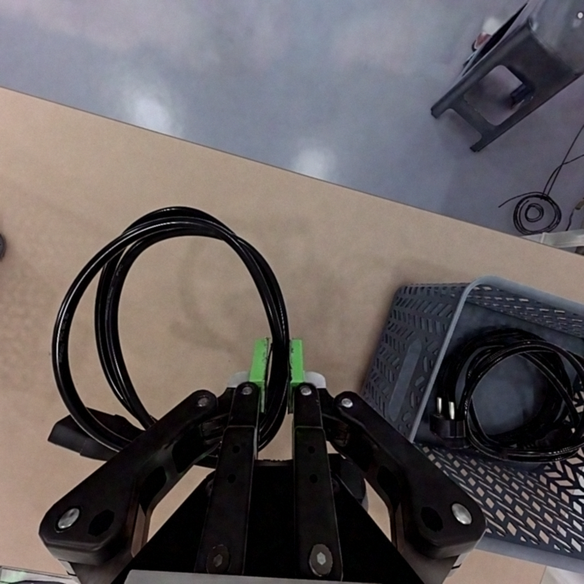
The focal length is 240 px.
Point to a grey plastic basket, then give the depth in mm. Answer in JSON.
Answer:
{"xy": [432, 309], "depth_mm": 227}

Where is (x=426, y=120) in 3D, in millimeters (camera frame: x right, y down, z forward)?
(665, -848, 1175)

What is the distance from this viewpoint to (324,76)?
44.66 inches

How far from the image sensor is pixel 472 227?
316 millimetres

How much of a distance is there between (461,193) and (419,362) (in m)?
1.367

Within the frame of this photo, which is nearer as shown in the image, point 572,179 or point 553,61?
point 553,61

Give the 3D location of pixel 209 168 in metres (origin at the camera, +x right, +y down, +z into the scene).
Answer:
(-0.102, -0.152, 0.293)

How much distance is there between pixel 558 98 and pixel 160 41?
1.951 meters

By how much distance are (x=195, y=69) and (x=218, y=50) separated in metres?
0.140

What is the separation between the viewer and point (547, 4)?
2.476ft

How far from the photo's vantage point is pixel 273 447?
328mm

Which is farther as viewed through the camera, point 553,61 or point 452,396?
point 553,61

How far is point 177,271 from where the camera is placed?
302 millimetres

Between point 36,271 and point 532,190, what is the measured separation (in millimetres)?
1888

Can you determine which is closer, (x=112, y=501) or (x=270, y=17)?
(x=112, y=501)

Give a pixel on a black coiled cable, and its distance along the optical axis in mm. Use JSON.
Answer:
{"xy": [159, 224], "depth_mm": 135}

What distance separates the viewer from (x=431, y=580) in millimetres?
66

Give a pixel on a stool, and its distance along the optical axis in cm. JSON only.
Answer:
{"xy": [542, 37], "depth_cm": 76.2}

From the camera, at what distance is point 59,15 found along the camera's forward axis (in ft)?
3.468

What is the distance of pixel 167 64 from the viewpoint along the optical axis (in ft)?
3.595
